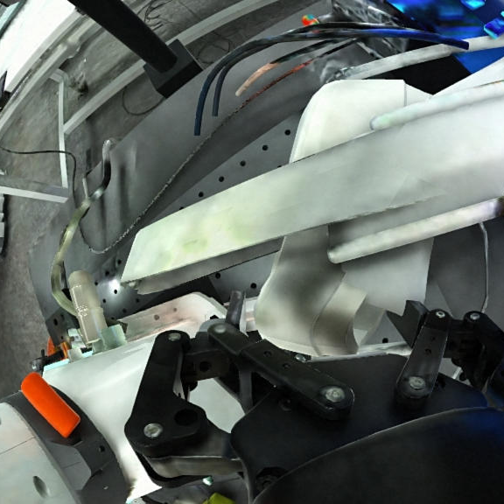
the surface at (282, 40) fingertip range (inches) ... 7.0
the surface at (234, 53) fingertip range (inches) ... 7.3
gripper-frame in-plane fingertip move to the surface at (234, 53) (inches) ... left: 2.1 and up: 6.6
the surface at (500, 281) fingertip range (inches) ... 7.7
